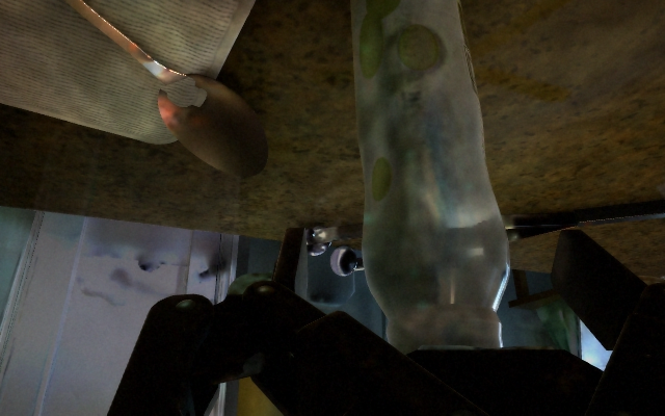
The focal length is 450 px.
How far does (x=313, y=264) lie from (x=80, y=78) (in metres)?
1.737

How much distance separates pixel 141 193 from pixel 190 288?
1.303 meters

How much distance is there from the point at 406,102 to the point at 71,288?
1658mm

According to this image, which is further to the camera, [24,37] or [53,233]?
[53,233]

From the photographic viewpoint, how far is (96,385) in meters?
1.441

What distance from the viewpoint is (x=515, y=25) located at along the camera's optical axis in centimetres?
25.5

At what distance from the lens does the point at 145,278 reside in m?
1.623

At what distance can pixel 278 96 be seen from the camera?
1.009ft

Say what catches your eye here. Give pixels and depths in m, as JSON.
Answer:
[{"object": "serving spoon", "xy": [223, 137], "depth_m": 0.323}]

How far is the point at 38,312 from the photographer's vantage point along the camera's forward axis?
1.448m

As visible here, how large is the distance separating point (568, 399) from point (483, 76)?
0.819ft

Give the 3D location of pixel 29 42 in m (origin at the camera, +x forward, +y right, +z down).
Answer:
(0.249, -0.168, -0.092)

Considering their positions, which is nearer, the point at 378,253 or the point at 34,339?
the point at 378,253

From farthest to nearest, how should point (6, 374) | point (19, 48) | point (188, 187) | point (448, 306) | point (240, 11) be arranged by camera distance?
point (6, 374) → point (188, 187) → point (19, 48) → point (240, 11) → point (448, 306)

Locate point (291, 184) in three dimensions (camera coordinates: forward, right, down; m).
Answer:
(0.426, -0.039, -0.022)

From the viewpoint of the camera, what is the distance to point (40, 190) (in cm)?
42.8

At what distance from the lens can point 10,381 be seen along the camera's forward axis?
1354 mm

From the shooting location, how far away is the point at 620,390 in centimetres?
7.6
